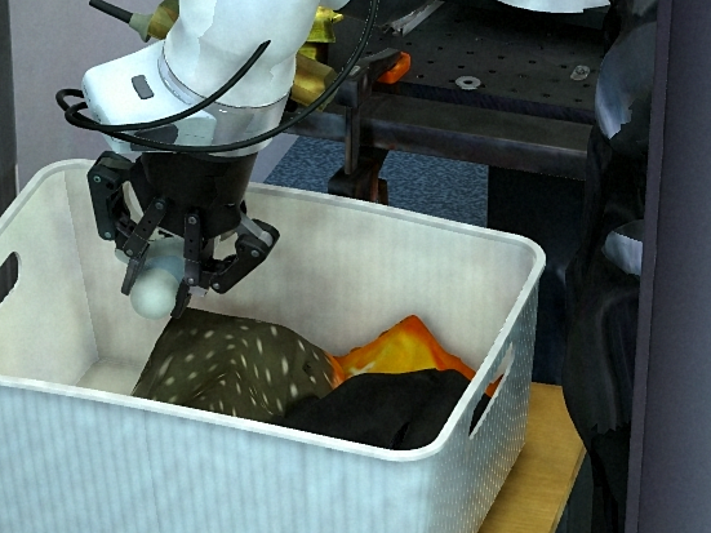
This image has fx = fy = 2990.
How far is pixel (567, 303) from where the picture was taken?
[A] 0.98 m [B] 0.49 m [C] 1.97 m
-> C
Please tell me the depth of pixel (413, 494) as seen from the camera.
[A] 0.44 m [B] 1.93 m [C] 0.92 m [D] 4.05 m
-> B
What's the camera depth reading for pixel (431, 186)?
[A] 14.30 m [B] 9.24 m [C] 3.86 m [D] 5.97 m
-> C
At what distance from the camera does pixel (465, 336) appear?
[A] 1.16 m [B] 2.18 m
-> B
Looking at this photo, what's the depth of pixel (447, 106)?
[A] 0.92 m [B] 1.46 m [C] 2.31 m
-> C
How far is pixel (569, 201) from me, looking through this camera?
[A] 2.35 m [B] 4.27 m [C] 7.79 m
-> A
